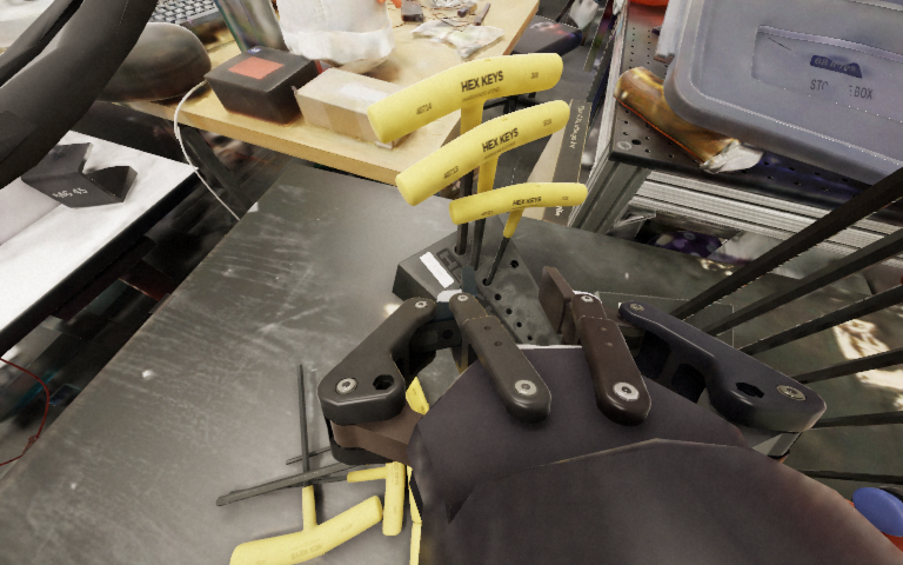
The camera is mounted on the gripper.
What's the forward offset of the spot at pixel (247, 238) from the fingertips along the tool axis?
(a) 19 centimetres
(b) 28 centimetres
(a)
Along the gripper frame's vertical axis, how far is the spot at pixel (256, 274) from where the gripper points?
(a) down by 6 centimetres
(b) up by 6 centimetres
(a)
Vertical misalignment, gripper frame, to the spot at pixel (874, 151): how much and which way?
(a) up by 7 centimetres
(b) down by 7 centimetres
(a)
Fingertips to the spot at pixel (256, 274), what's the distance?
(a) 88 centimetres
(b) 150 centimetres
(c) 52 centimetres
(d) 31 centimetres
(d)
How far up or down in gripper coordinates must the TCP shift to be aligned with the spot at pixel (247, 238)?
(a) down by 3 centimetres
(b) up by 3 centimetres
(a)
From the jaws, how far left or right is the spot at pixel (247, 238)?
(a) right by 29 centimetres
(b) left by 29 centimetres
(b)
